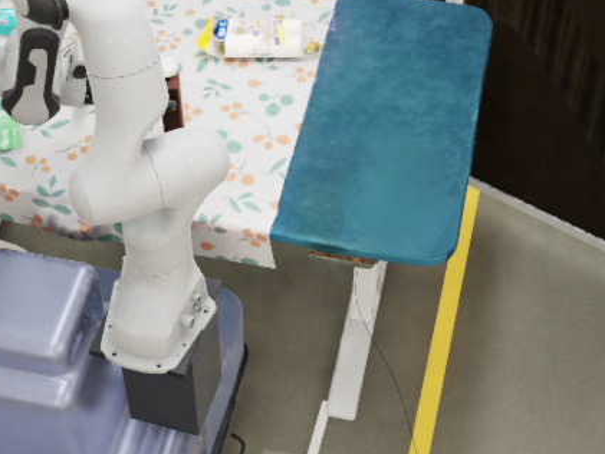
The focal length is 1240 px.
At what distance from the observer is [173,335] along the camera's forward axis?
208.0cm

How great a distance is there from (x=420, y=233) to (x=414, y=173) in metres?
0.148

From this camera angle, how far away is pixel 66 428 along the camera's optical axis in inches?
85.42

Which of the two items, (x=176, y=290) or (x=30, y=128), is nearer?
(x=176, y=290)

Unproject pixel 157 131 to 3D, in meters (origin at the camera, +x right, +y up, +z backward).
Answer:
(-0.286, 0.188, -2.433)

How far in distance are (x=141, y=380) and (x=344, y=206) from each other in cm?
49.6

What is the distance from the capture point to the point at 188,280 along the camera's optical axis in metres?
2.084

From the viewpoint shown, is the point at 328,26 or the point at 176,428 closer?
the point at 176,428

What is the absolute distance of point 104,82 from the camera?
1779 millimetres

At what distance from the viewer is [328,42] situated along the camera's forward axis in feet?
8.544

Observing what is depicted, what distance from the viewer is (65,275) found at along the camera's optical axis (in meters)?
2.178

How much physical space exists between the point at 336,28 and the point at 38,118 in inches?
30.42

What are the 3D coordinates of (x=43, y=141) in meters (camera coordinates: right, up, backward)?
(-0.505, 0.167, -2.410)

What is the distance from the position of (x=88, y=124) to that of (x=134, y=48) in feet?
2.327

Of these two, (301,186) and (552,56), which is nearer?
(301,186)

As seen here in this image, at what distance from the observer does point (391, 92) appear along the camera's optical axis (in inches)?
99.02

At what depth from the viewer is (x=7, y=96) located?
2.093 metres

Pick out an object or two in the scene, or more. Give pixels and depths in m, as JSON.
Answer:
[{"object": "green packet", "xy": [5, 132], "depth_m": 2.411}, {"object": "white garbage bag rolls", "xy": [278, 43], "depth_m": 2.534}]
